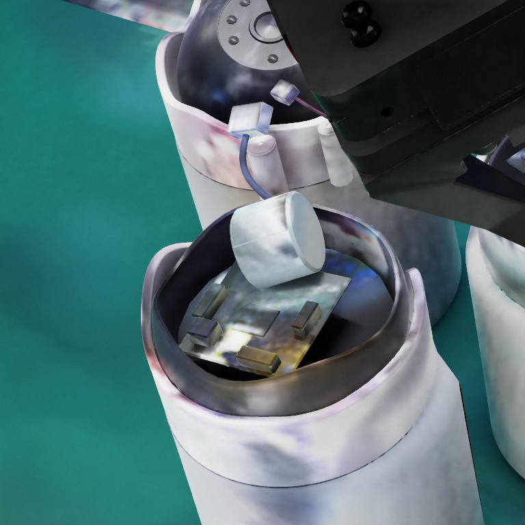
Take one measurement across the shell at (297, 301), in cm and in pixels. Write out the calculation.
Physical size ≈ 7.4 cm
Opposite edges: (155, 341), (403, 273)
Apparent size = √((403 − 155)² + (341 − 273)²) = 257 px
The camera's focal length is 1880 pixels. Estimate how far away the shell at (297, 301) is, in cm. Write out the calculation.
Depth = focal length × physical size ÷ apparent size = 1880 × 7.4 ÷ 257 = 54.1 cm
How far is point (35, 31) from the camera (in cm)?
87.2
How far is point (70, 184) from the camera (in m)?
0.79
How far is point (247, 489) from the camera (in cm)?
54.8
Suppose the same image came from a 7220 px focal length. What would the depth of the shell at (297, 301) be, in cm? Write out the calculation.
Depth = focal length × physical size ÷ apparent size = 7220 × 7.4 ÷ 257 = 207.9 cm
